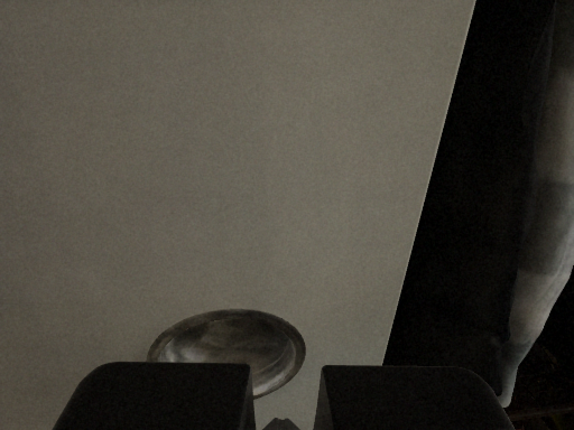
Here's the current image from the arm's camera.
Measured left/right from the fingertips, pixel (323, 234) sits 1.4 cm right.
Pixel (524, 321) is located 14.0 cm from the end effector's fingertips.
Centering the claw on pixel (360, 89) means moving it 2.2 cm right and 11.6 cm up.
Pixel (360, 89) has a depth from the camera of 11.2 cm.
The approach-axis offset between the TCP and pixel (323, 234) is 1.8 cm.
